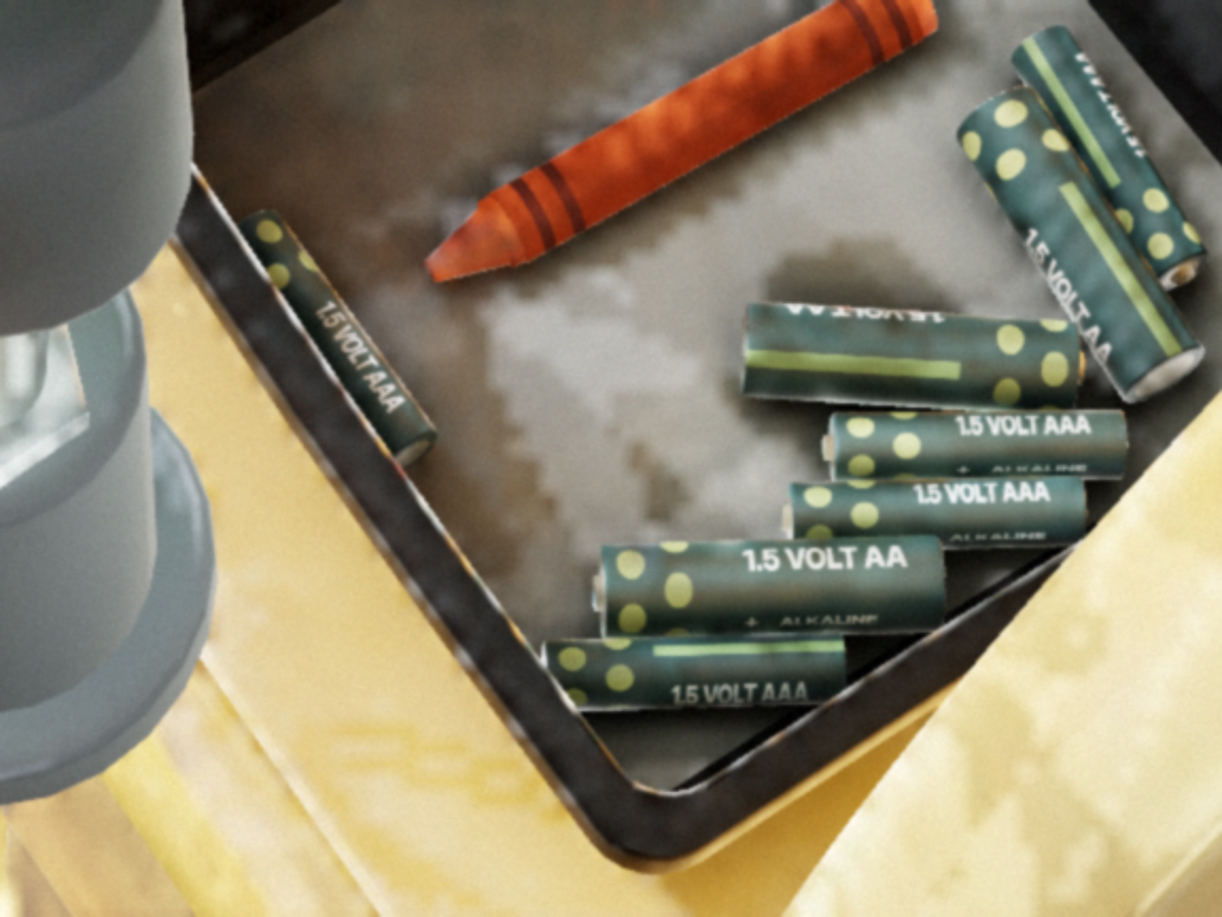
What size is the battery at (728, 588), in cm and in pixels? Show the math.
Real span ≈ 5.1 cm
Edge pixels: (592, 592), (945, 583)
Span in the image = √((945 - 592)² + (592 - 583)²) = 353 px
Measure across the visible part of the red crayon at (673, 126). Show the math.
Real span ≈ 1.2 cm
Edge pixels: (659, 100), (696, 167)
Span in the image = √((696 - 659)² + (167 - 100)²) = 77 px
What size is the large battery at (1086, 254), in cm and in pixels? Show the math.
Real span ≈ 5.1 cm
Edge pixels: (986, 99), (1171, 385)
Span in the image = √((1171 - 986)² + (385 - 99)²) = 341 px
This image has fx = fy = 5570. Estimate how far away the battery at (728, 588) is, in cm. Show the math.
Depth = focal length × real span / span in the image = 5570 × 5.1 / 353 = 80.5 cm
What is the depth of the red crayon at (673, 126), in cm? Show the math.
Depth = focal length × real span / span in the image = 5570 × 1.2 / 77 = 86.8 cm
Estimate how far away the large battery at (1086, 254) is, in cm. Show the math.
Depth = focal length × real span / span in the image = 5570 × 5.1 / 341 = 83.3 cm
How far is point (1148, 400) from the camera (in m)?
0.833
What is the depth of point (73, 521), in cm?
36.5
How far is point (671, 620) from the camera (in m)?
0.802
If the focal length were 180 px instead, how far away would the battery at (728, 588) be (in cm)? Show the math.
Depth = focal length × real span / span in the image = 180 × 5.1 / 353 = 2.6 cm
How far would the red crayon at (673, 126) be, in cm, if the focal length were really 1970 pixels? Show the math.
Depth = focal length × real span / span in the image = 1970 × 1.2 / 77 = 30.7 cm
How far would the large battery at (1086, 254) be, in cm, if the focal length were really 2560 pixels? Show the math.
Depth = focal length × real span / span in the image = 2560 × 5.1 / 341 = 38.3 cm
